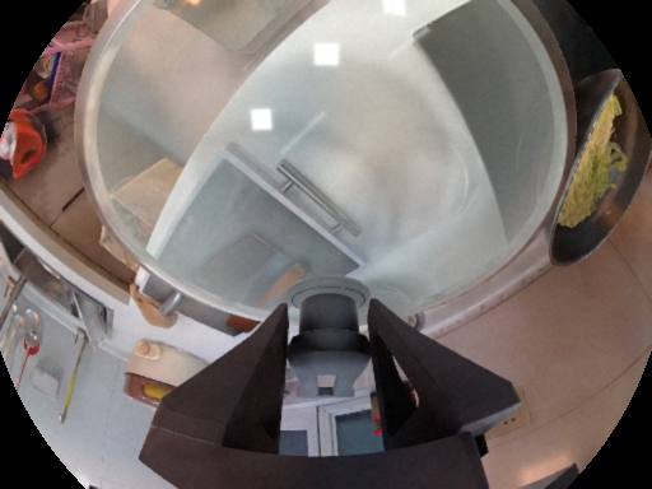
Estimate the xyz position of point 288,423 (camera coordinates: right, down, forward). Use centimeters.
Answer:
(-15.4, 73.6, 76.9)

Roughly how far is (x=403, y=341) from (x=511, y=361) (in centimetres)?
50.8

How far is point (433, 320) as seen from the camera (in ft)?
1.715

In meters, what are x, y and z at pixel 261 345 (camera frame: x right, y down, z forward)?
(-0.020, 0.032, 0.067)

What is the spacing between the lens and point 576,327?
0.855ft

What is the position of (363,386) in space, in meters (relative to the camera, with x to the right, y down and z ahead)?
(0.105, 0.397, 0.572)

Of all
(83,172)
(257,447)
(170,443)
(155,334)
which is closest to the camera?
(170,443)

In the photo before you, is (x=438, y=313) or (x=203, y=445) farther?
(x=438, y=313)

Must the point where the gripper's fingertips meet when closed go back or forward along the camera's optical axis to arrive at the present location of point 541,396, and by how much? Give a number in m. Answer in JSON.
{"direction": "forward", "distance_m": 0.140}

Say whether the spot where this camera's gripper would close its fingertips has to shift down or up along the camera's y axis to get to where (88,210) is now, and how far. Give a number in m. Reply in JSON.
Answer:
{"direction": "up", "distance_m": 0.146}

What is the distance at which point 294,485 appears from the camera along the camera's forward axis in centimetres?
2.6

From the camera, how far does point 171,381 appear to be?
569 mm

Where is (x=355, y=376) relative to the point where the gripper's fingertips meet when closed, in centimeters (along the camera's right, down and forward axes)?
(1.7, 4.6, 1.4)

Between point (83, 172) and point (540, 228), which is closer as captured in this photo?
point (83, 172)

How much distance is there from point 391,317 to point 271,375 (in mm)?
55

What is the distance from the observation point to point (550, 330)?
30.7cm

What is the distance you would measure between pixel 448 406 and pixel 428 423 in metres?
0.012

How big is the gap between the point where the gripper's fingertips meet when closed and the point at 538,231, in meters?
0.155

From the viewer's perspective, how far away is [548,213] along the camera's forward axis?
104 millimetres

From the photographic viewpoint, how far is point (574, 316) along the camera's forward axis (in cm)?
27.3

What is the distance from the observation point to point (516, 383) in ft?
1.013

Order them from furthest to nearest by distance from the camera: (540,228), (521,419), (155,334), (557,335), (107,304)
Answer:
(155,334) > (107,304) > (557,335) > (521,419) > (540,228)

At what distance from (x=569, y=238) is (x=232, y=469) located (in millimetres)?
476

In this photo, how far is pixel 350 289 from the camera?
0.356 ft

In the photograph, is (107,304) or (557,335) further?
(107,304)

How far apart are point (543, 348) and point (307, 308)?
0.526 metres

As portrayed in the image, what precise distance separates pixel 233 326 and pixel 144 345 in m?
0.466
